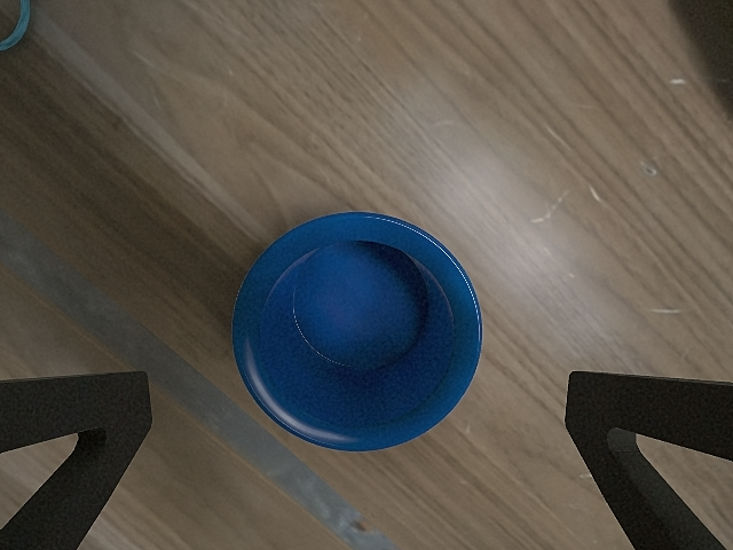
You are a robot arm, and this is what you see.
1. Of the spot at pixel (686,490) and the loose yarn at pixel (2,47), which has the smaller depth? Answer in a sentence.
For the spot at pixel (686,490) versus the loose yarn at pixel (2,47), closer to the camera is the loose yarn at pixel (2,47).
2. Of the blue bowl at pixel (310,355) and the spot at pixel (284,382), which has the smaller depth? Answer in a sentence.
For the blue bowl at pixel (310,355) versus the spot at pixel (284,382), closer to the camera is the spot at pixel (284,382).
3. Of the spot at pixel (265,474) and the spot at pixel (290,1), which has the smaller depth? Answer in a sentence.
For the spot at pixel (265,474) versus the spot at pixel (290,1), closer to the camera is the spot at pixel (290,1).
4. Can you measure the blue bowl at pixel (310,355) to the loose yarn at pixel (2,47), in cm? No need to be exact. Answer in a sentence.
The real-world distance between the blue bowl at pixel (310,355) and the loose yarn at pixel (2,47) is approximately 17 cm.
